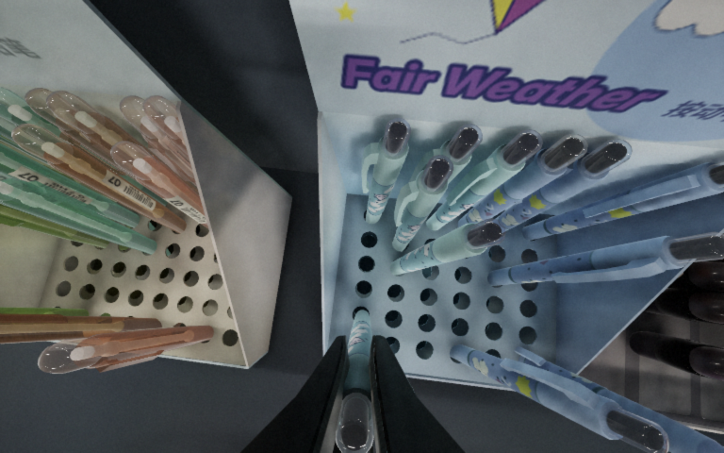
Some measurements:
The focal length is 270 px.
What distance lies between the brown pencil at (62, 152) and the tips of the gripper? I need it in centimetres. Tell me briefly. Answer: About 13.1 centimetres.
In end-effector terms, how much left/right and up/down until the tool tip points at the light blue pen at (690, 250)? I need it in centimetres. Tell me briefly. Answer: Shift it 10.4 centimetres right and 3.6 centimetres up.
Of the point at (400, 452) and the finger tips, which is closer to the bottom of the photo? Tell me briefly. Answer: The point at (400, 452) is nearer the bottom of the photo than the finger tips.
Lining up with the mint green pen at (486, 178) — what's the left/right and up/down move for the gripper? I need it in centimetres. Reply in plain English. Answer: 4.9 centimetres right and 5.4 centimetres up to line up with the mint green pen at (486, 178).
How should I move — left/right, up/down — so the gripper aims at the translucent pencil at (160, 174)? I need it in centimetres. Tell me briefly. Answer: Correction is 7.5 centimetres left and 5.6 centimetres up.
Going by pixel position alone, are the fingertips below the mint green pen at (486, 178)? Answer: Yes.
